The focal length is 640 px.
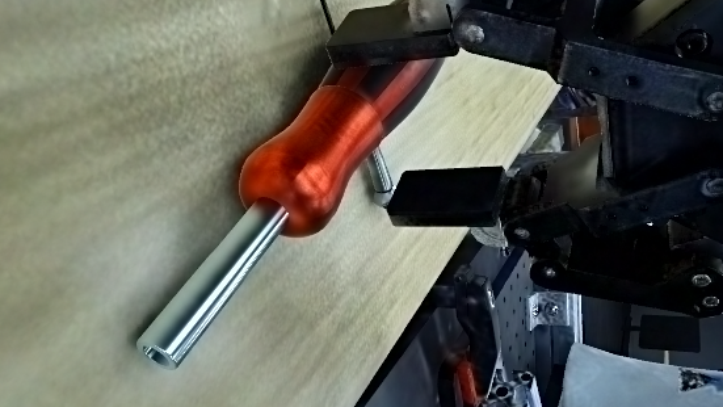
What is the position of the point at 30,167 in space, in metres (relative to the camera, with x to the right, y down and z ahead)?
(-0.064, -0.007, 0.134)

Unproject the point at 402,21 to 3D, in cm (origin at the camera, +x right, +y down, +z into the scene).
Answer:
(1.2, -4.9, 17.3)

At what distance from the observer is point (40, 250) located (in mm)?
135

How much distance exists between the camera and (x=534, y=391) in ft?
1.648

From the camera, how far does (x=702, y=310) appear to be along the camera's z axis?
191 millimetres

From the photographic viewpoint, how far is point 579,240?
211 millimetres

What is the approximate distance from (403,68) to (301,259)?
72mm

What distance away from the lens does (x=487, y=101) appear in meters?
0.417

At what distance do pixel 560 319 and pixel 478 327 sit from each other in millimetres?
244

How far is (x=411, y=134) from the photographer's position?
30.3cm

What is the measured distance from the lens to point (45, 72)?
136 mm

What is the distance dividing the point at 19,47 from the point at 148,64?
0.033 metres

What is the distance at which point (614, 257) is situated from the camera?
19.8 cm

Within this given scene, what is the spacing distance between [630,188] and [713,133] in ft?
0.081

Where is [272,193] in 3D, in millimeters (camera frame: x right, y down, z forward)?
(-23, -3, 175)

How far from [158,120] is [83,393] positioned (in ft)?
0.211

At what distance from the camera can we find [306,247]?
0.728ft
